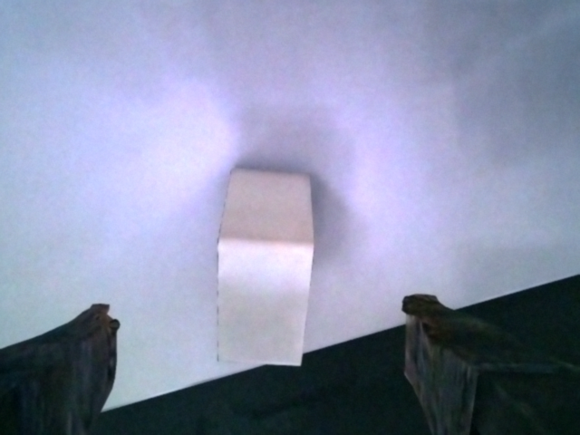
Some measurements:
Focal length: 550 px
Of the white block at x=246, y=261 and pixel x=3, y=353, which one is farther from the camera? The white block at x=246, y=261
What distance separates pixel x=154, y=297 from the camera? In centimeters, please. 17.0 cm
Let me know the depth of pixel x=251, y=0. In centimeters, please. 12.8 cm
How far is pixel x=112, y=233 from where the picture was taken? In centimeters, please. 15.9 cm
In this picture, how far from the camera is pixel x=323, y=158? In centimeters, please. 14.7 cm
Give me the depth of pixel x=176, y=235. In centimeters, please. 15.9 cm
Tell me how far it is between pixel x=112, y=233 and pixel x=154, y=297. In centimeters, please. 2.5 cm
